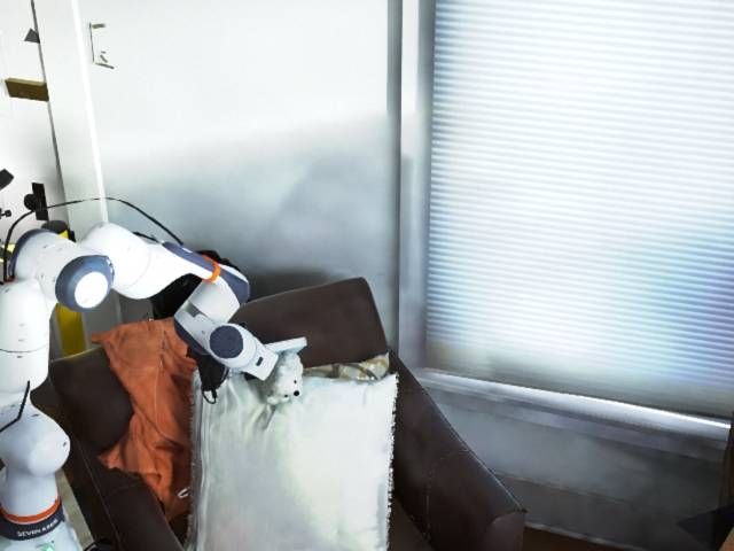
Depth comparison of the spot at (x=586, y=412) and the spot at (x=101, y=488): the farther is the spot at (x=586, y=412).
Measured point to point, the spot at (x=586, y=412) and the white plush bear at (x=281, y=392) are 0.96 m apart.
For the white plush bear at (x=281, y=392) versus the spot at (x=645, y=452), closer to the camera is the white plush bear at (x=281, y=392).
In the real scene, the spot at (x=223, y=290) and the spot at (x=101, y=488) are separated by 0.65 m, point to point.
In this image, the depth of the spot at (x=223, y=290) is roughly 2.49 m.
The z-distance from the camera to the spot at (x=240, y=196) is 3.36 m.
